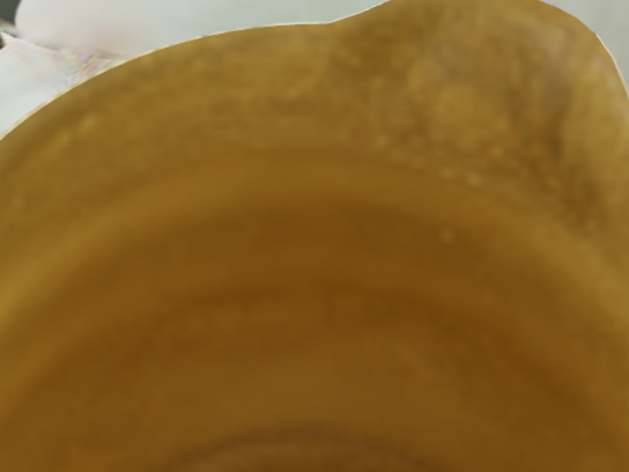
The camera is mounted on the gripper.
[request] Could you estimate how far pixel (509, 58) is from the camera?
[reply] 0.157m
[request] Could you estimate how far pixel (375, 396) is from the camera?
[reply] 0.247m
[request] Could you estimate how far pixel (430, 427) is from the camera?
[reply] 0.246m
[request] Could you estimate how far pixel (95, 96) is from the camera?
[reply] 0.145m
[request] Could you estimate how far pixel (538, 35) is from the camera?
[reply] 0.154m
